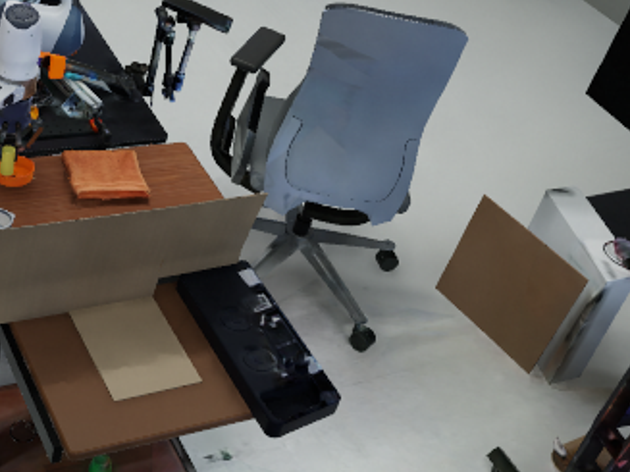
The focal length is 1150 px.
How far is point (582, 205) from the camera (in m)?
3.515
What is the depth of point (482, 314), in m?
3.609
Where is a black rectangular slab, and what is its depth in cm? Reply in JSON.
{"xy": [262, 328], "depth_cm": 241.8}
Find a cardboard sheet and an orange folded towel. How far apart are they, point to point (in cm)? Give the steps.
Cardboard sheet: at (122, 336), depth ≈ 238.2 cm
Orange folded towel: at (83, 174), depth ≈ 254.2 cm
Gap across the image ≈ 35.8 cm
Depth gap = 254.2 - 238.2 = 16.0 cm
Distance = √(gap across the image² + depth gap²) = √(35.8² + 16.0²) = 39.2 cm
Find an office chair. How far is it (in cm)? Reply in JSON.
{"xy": [390, 87], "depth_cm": 289.5}
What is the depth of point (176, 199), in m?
2.577
